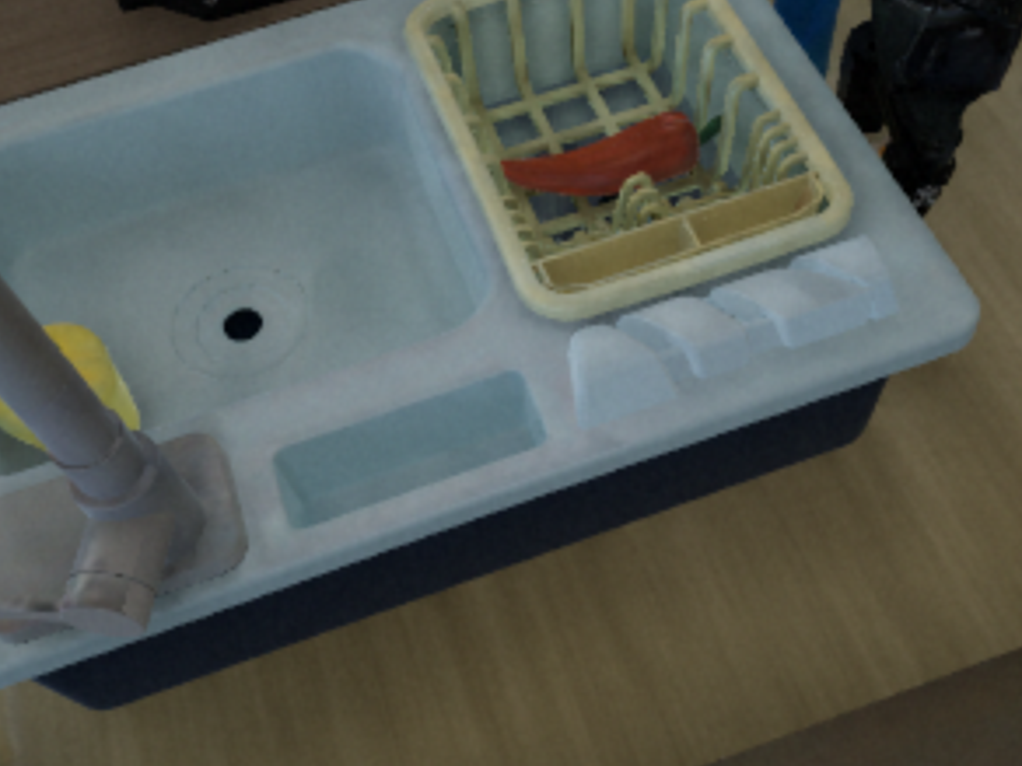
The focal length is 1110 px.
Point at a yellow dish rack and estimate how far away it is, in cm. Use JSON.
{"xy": [649, 271], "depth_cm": 40.3}
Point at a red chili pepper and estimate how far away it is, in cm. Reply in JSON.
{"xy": [607, 162], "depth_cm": 47.0}
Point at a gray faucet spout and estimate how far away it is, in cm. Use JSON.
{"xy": [141, 526], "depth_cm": 33.0}
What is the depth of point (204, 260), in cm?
50.5
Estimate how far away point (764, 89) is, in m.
0.445
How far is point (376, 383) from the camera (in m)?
0.396
